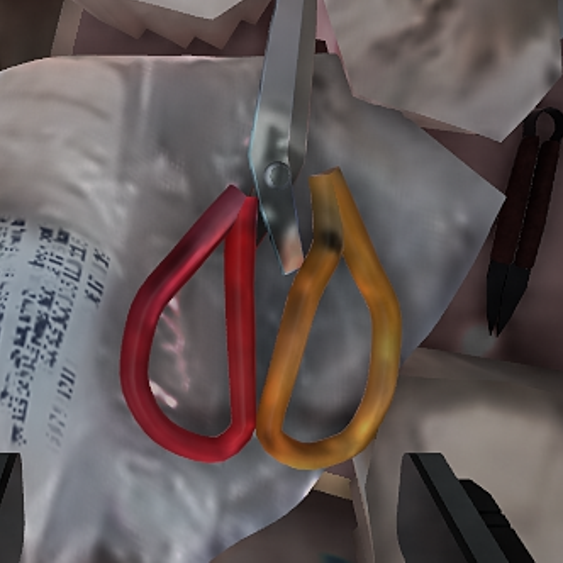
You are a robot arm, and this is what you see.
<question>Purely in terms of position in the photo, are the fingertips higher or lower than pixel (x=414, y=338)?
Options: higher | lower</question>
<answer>lower</answer>
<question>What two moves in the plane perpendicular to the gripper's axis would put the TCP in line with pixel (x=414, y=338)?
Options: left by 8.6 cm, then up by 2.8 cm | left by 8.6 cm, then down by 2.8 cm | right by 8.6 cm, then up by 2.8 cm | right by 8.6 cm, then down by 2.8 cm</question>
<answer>right by 8.6 cm, then down by 2.8 cm</answer>
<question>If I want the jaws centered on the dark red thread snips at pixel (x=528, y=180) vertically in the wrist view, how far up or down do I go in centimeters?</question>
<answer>Up by 1.9 cm.</answer>
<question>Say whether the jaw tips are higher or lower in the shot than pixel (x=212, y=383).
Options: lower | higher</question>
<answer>lower</answer>
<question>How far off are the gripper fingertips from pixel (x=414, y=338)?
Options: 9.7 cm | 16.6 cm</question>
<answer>16.6 cm</answer>
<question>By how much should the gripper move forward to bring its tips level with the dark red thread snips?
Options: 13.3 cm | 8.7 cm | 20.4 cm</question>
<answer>20.4 cm</answer>
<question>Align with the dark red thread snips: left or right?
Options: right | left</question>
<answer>right</answer>
